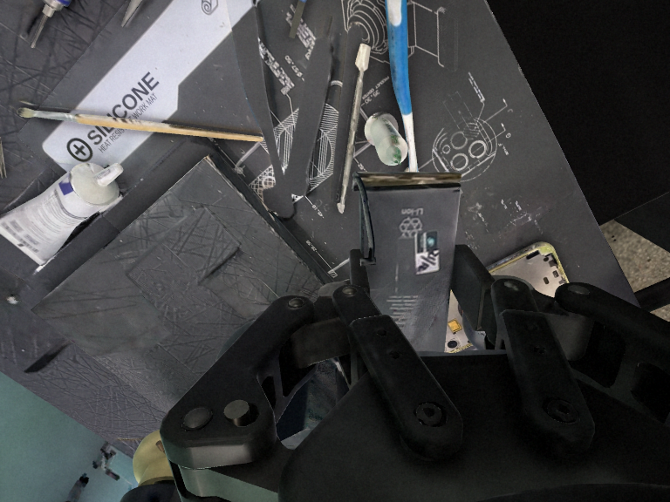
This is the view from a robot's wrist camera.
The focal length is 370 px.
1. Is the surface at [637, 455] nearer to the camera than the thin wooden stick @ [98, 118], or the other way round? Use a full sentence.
In the depth comparison of the thin wooden stick @ [98, 118] and the surface at [637, 455], the closer one is the surface at [637, 455].
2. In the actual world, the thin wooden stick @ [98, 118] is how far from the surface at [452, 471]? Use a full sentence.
The segment joining the thin wooden stick @ [98, 118] and the surface at [452, 471] has a length of 33.7 cm.
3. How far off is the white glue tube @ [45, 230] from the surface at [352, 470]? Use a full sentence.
Measured in 3D, the distance from the surface at [352, 470] to the white glue tube @ [45, 230] is 36.0 cm.
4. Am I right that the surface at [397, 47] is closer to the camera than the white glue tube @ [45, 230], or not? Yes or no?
yes
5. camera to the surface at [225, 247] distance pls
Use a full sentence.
In camera coordinates, the surface at [225, 247] has a depth of 32.0 cm.
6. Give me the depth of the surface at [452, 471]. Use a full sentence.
From where the picture was taken, the surface at [452, 471] is about 6.7 cm away.
